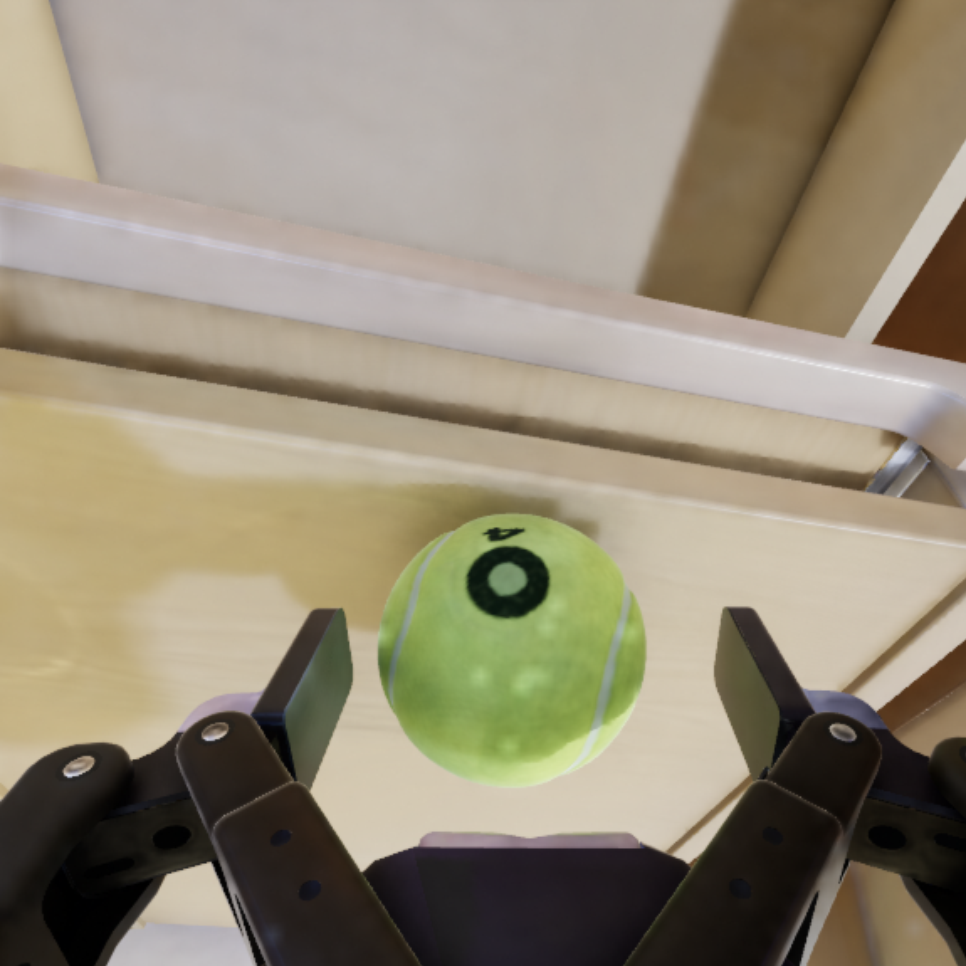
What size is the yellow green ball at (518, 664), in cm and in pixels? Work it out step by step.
True size ≈ 6.0 cm
Endpoints: (452, 531), (572, 770)
Size in the image = √((572 - 452)² + (770 - 531)²) = 267 px
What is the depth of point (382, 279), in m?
0.162
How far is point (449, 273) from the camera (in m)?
0.169
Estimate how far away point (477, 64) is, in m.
0.240
